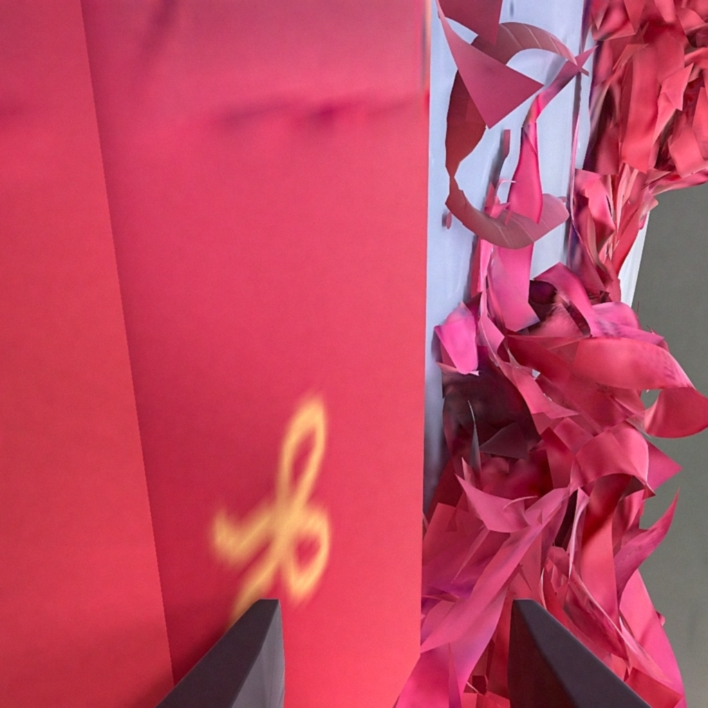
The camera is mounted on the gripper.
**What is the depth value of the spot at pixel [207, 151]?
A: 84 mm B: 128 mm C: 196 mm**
A: 84 mm

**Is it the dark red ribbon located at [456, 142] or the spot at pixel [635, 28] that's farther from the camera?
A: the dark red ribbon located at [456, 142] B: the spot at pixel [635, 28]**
B: the spot at pixel [635, 28]

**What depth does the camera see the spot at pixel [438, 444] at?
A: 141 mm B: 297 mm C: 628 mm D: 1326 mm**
B: 297 mm

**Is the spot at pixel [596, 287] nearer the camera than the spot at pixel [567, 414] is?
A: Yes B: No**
B: No

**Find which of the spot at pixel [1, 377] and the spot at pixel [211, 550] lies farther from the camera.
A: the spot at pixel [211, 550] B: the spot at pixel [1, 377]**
A: the spot at pixel [211, 550]

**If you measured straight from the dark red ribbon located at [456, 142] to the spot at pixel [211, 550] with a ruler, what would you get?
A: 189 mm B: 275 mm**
A: 189 mm

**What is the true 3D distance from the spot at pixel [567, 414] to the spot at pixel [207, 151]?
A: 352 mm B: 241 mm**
B: 241 mm

